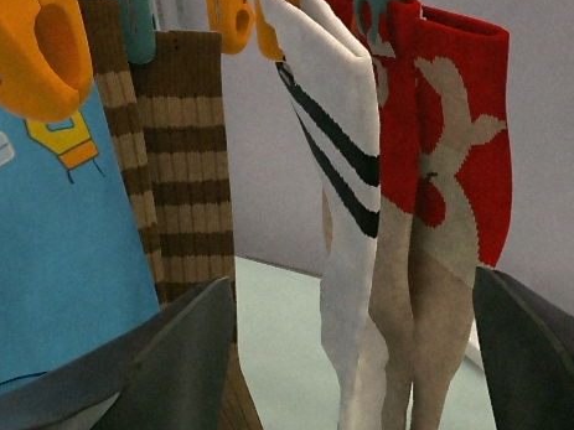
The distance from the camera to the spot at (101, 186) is 211mm.
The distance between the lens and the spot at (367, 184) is 148mm.
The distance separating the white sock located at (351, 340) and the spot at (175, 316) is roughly 67mm.
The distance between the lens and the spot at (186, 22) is 681mm.
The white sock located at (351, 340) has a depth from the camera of 171mm.
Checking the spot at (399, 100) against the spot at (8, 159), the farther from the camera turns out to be the spot at (399, 100).
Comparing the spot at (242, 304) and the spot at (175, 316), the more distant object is the spot at (242, 304).
